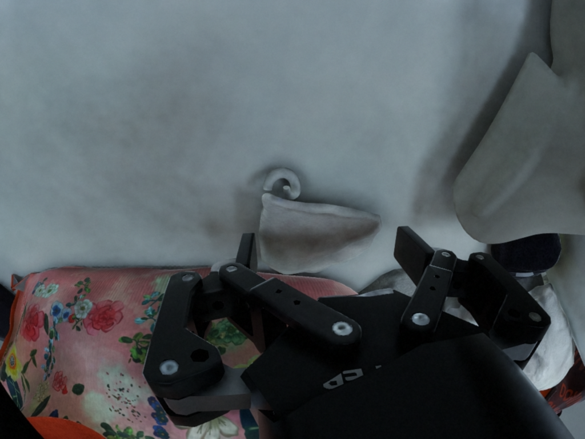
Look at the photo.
> Measured from the camera, is the surface at (555, 197) farther than the surface at (433, 303)? Yes or no?
Yes
> Find the real distance, not the image one, between the surface at (555, 197) and the surface at (147, 231). No need to be exact.
Estimated: 10 inches.
> Find the distance between the surface at (147, 231) and the camera. No need to be exact.
Close to 7 inches.
> I need to know: is the surface at (83, 273) over 3.2 inches from the camera? Yes or no?
Yes
> The surface at (279, 167) is how far from the camera? No need to be exact.
Depth: 6 inches.
